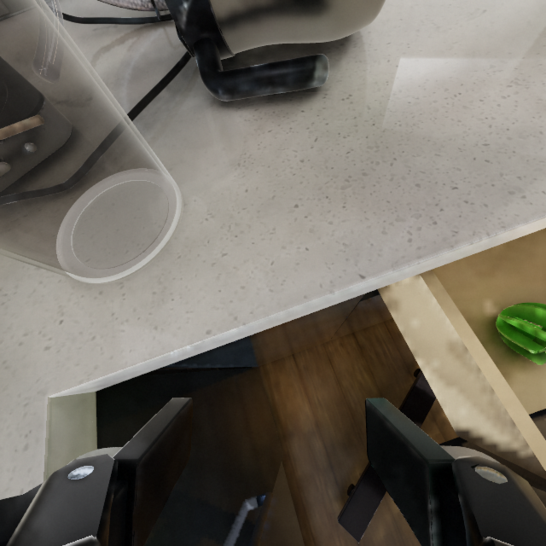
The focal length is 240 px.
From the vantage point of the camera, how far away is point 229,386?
0.528 meters

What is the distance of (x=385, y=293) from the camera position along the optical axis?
1.014 ft

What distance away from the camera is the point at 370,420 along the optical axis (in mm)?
84

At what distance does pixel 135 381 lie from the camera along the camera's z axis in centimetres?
25.7

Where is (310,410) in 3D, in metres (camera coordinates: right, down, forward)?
(0.149, 0.539, 0.923)

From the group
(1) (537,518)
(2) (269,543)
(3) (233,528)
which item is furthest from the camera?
(2) (269,543)

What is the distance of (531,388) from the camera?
0.845ft

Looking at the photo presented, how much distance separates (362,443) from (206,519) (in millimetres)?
777

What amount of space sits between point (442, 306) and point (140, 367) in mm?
246

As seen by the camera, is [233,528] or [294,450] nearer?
[233,528]

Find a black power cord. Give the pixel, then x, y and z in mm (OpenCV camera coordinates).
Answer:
(148, 99), at (-122, -170, 231)

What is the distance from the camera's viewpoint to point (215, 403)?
42.6cm

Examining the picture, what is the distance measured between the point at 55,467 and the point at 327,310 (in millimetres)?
280

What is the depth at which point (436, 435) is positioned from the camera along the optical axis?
0.842 meters

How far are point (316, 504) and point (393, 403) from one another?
1.460 feet

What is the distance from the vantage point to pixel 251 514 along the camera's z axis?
0.405 meters

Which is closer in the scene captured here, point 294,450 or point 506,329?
point 506,329

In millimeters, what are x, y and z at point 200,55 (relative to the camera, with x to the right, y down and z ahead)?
(-65, -194, 210)
